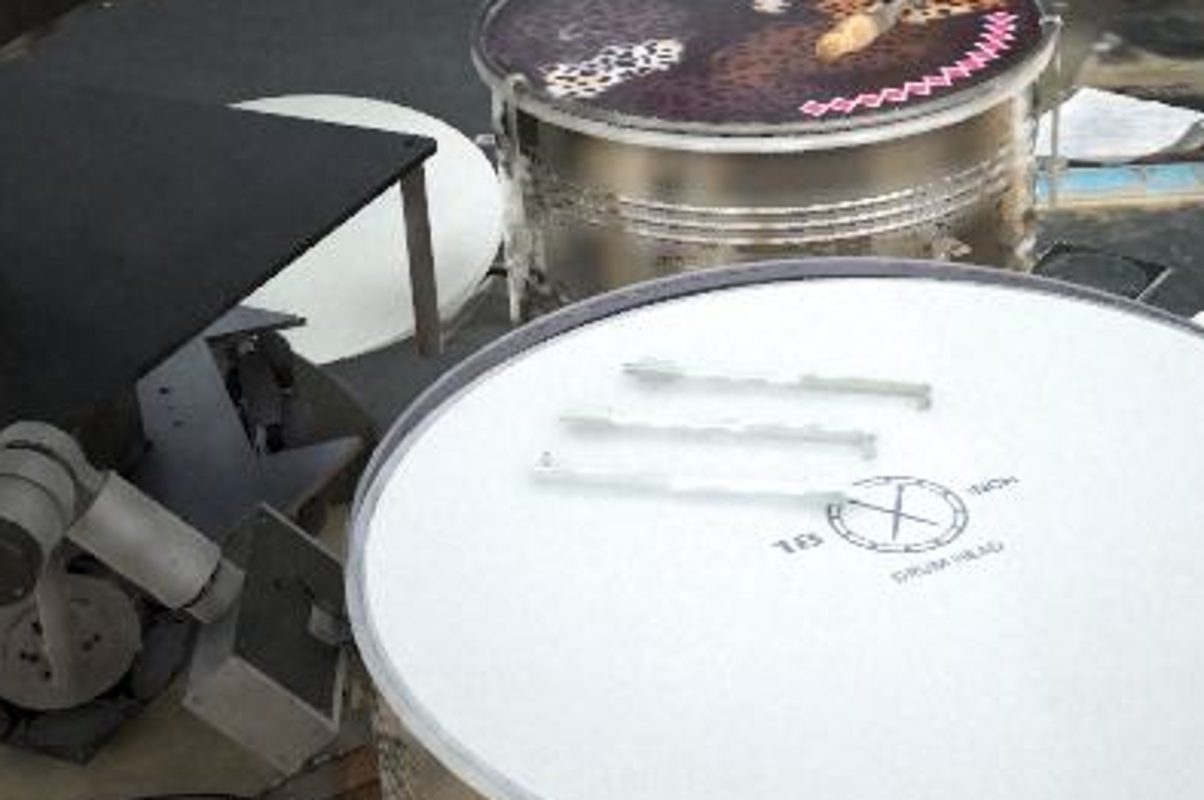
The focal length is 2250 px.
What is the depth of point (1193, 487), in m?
1.008
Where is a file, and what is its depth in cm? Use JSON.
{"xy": [857, 25], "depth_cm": 149.5}
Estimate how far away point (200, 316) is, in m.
1.488
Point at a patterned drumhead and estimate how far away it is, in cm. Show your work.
Pixel: (646, 65)
Endpoints: (471, 38), (1057, 38)
Apparent span = 1057 − 471 = 586 px
Actual span ≈ 41.3 cm
Depth = focal length × actual span / apparent span = 2250 × 41.3 / 586 = 158.6 cm
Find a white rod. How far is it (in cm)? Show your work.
Pixel: (838, 490)
Endpoints: (531, 467), (864, 490)
Apparent span = √((864 − 531)² + (490 − 467)²) = 334 px
Actual span ≈ 14.8 cm
Depth = focal length × actual span / apparent span = 2250 × 14.8 / 334 = 99.7 cm
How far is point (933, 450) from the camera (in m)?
1.033
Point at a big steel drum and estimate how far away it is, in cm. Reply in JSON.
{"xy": [658, 291], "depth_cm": 117.2}
